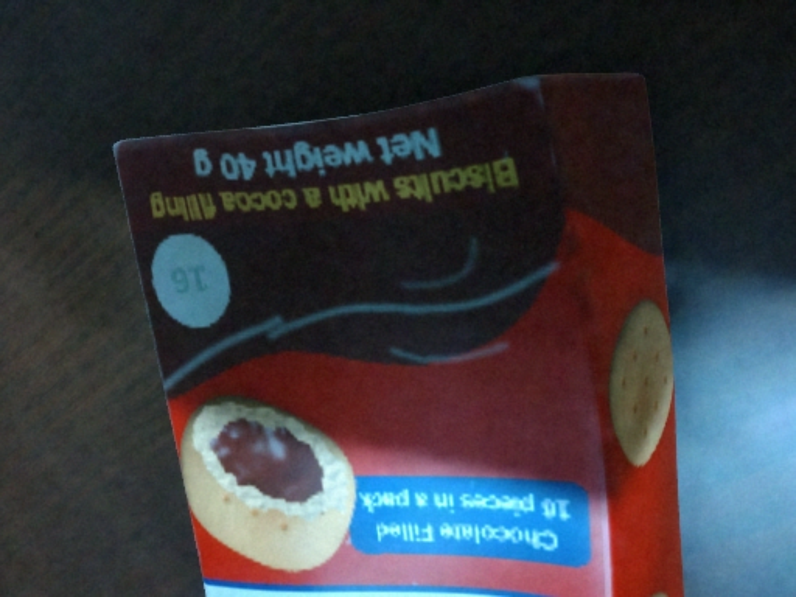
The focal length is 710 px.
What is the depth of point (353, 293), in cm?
8.3
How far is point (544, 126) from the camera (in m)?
0.074
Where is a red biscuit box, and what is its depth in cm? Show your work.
Pixel: (308, 336)
Edge pixels: (160, 376), (669, 330)
Size in the image = √((669 - 160)² + (376 - 330)²) = 511 px
Actual size ≈ 6.6 cm
Distance from the camera = focal length × actual size / size in the image = 710 × 6.6 / 511 = 9.2 cm
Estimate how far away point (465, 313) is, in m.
0.080
